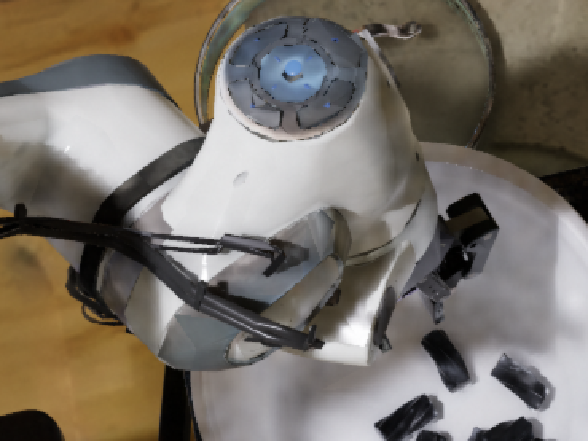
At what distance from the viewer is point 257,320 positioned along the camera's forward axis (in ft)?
2.97

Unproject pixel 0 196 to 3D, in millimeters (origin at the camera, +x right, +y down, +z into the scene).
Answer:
(-142, -12, 973)

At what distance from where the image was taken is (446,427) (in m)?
1.35

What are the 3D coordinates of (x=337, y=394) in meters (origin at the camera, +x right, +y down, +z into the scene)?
(0.030, 0.119, 1.368)

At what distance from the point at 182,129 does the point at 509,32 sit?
59.9 cm

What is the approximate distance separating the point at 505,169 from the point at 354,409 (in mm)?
206

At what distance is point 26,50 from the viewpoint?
8.521 ft

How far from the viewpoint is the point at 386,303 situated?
3.443ft

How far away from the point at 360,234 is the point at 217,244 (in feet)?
0.38

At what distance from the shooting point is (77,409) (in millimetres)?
2380

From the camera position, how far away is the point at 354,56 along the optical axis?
935mm

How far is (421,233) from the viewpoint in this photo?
1053 mm

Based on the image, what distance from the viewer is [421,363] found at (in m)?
1.37

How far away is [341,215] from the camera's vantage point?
0.97 meters

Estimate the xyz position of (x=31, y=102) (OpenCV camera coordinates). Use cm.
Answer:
(-12.6, -5.6, 96.3)
